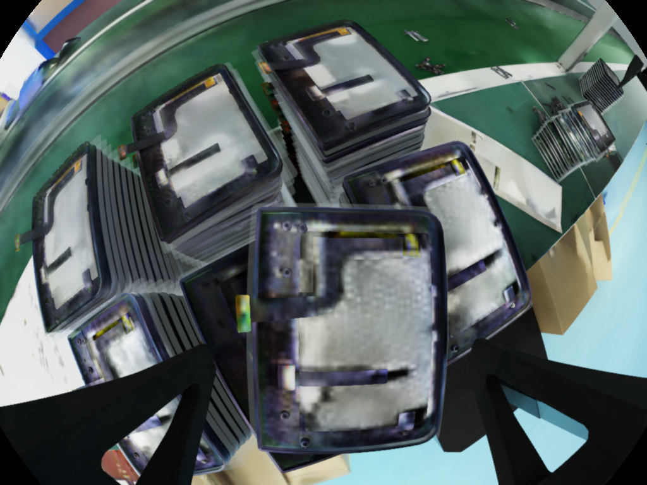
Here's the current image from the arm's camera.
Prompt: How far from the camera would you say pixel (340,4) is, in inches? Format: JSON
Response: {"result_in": 16.8}

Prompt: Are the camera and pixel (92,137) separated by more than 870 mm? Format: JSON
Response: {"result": false}

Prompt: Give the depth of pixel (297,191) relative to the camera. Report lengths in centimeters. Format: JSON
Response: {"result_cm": 32.8}

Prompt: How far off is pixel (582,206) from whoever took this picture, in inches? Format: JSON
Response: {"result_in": 12.7}

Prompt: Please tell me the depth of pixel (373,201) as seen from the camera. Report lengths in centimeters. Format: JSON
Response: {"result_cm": 13.8}

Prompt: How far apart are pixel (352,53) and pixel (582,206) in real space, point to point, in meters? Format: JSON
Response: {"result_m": 0.527}

